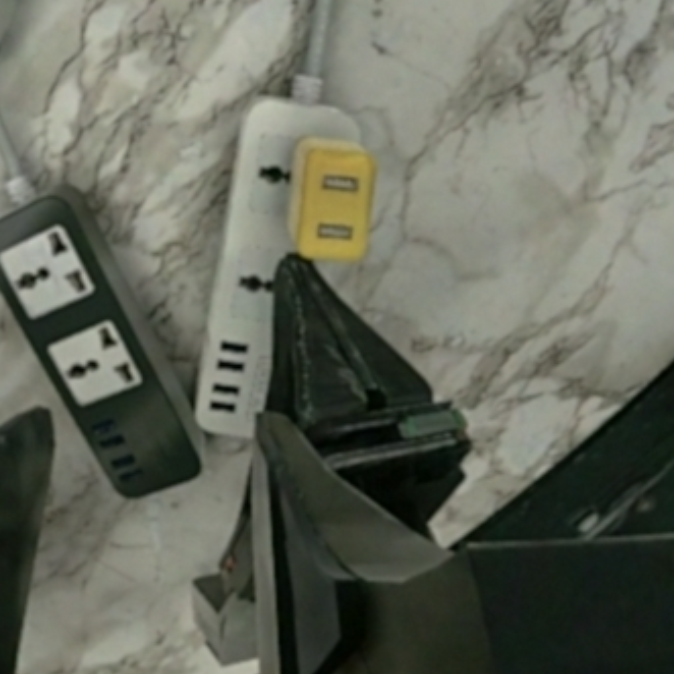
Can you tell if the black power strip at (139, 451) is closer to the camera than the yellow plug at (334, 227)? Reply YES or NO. NO
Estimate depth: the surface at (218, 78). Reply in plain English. Its depth is about 29.6 centimeters.
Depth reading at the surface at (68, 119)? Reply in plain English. It's about 29.1 centimeters away.
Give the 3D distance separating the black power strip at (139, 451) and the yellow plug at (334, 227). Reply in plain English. Best guess: 15.4 centimeters.
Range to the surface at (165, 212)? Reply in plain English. 31.7 centimeters.
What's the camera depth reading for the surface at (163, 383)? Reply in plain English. Depth: 32.1 centimeters.
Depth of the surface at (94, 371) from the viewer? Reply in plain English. Estimated at 30.9 centimeters.
